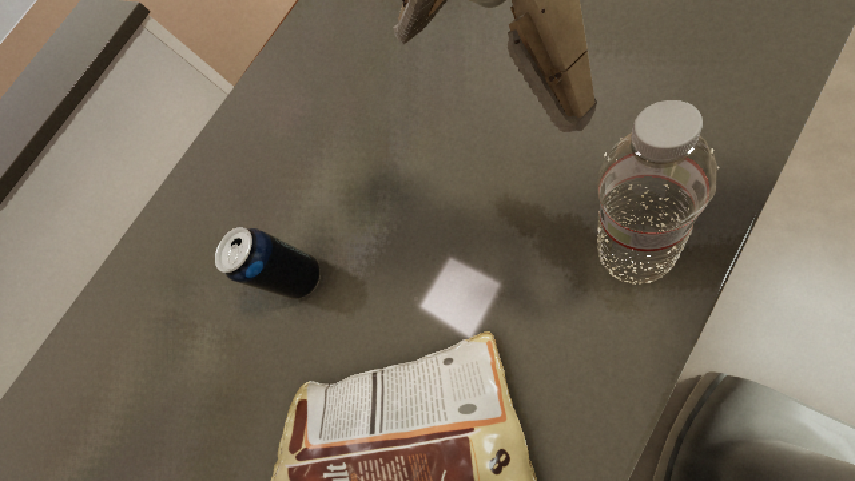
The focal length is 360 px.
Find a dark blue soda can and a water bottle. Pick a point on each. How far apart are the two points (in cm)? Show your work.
Dark blue soda can: pixel (257, 267), depth ≈ 40.6 cm
Water bottle: pixel (635, 253), depth ≈ 26.3 cm
Gap in the image plane ≈ 34.5 cm
Depth gap = 40.6 − 26.3 = 14.3 cm
Total distance = √(gap in the image plane² + depth gap²) = √(34.5² + 14.3²) = 37.3 cm
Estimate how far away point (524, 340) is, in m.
0.362
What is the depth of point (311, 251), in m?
0.527
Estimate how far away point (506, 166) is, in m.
0.444
